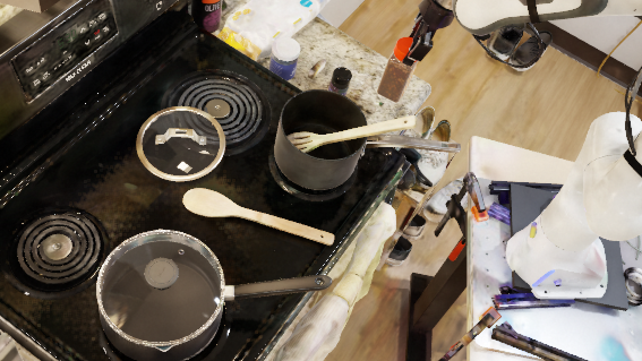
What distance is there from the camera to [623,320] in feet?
4.959

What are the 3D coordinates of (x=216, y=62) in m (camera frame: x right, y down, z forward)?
(-0.235, -0.265, 1.576)

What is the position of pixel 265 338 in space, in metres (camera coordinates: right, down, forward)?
(-0.098, 0.280, 1.235)

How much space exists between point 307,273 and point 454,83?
1831 mm

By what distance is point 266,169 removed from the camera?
144.3 cm

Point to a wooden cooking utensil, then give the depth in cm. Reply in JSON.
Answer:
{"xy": [219, 206], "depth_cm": 135.8}

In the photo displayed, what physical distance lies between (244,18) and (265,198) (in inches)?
19.28

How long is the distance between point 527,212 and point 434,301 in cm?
52.6

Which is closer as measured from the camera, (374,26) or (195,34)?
(195,34)

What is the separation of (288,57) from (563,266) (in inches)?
29.18

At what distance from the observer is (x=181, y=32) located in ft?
5.217

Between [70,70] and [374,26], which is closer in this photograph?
[70,70]

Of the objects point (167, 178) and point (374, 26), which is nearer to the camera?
point (167, 178)

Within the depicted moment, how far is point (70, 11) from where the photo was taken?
1.204m

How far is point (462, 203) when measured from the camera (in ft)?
8.333

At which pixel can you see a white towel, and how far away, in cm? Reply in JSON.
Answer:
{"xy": [299, 351], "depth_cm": 130.5}

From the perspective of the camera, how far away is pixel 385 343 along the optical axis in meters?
2.255

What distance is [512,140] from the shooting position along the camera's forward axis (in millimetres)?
2836

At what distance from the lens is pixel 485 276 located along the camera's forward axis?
4.961 feet
